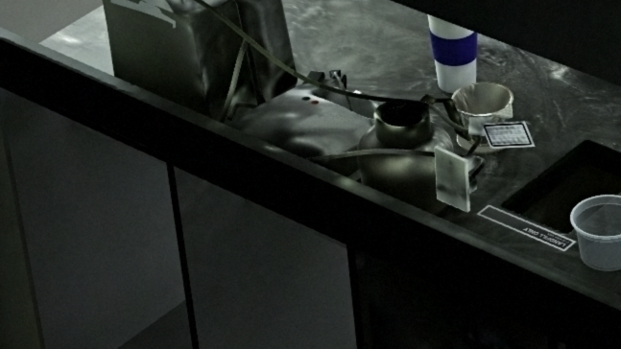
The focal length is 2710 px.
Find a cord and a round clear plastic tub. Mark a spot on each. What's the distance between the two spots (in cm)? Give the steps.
Cord: pixel (402, 151), depth ~ 440.0 cm
Round clear plastic tub: pixel (611, 217), depth ~ 438.5 cm
Gap across the image ~ 35.5 cm
Depth gap = 440.0 - 438.5 = 1.5 cm
Distance = sqrt(gap across the image**2 + depth gap**2) = sqrt(35.5**2 + 1.5**2) = 35.5 cm
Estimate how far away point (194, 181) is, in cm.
477.8
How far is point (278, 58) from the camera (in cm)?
479.5
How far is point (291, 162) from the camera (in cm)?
449.0
